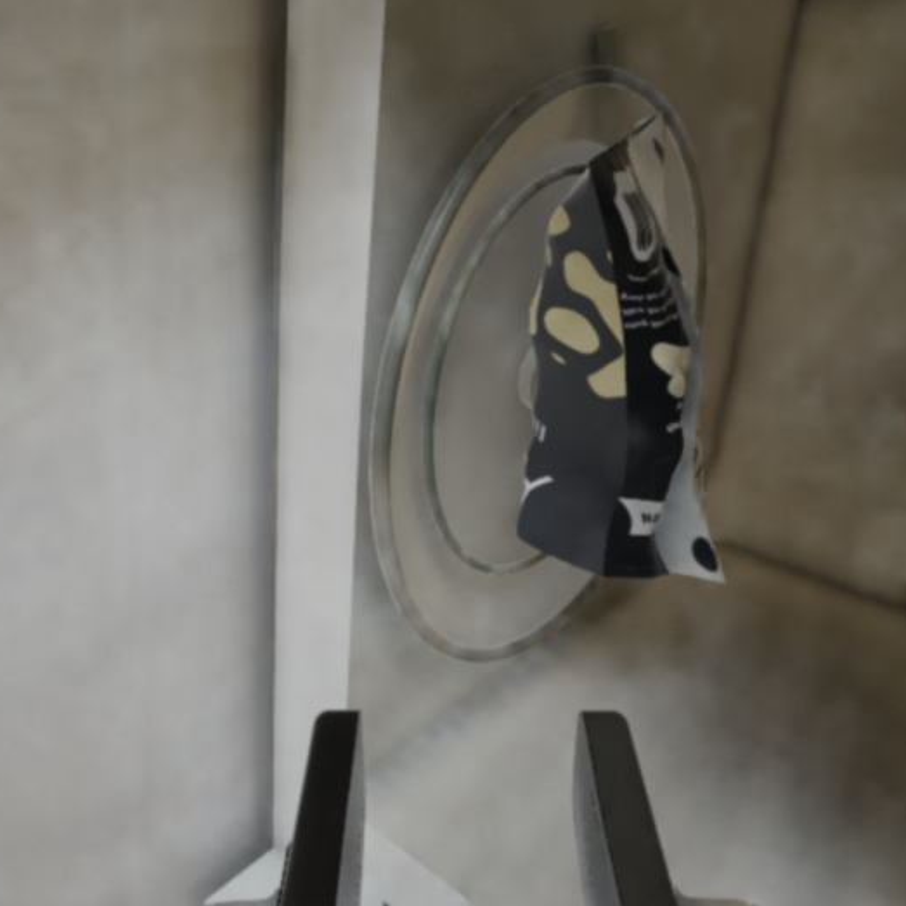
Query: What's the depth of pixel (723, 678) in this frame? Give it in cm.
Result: 40.0 cm.
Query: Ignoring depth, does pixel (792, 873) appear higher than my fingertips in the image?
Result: Nope.
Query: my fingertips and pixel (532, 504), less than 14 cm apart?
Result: Nope.
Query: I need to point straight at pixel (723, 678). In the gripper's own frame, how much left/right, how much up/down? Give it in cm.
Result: 13.4 cm to the right, 18.6 cm down.
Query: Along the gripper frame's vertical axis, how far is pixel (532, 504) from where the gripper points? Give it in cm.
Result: 6.0 cm down.
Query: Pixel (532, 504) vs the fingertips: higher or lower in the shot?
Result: Higher.
